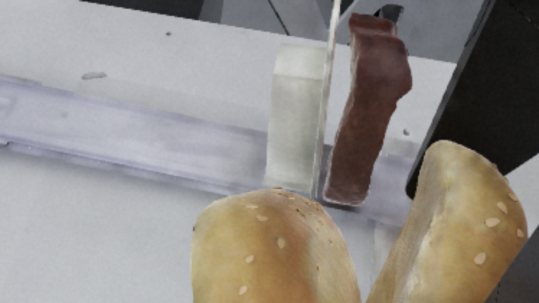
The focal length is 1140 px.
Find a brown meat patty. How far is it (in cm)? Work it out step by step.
Position in the image: (378, 64)
Edge pixels: (357, 205), (385, 18)
Span in pixels = √((385 - 357)² + (205 - 18)²) = 189 px
Real span ≈ 5.9 cm
Distance = focal length × real span / span in pixels = 1140 × 5.9 / 189 = 35.6 cm
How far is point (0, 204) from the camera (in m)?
0.36
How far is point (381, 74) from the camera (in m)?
0.33
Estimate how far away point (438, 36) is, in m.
0.68
